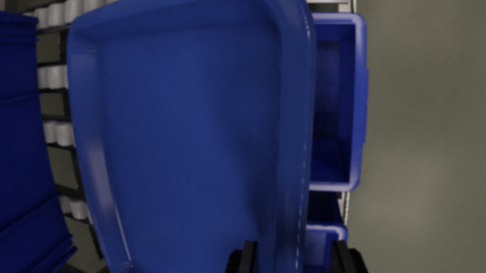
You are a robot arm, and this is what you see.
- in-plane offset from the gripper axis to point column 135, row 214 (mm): left by 150, then down by 43
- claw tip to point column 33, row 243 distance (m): 0.331
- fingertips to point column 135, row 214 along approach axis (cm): 10.4
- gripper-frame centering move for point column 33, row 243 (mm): left by 305, then down by 100
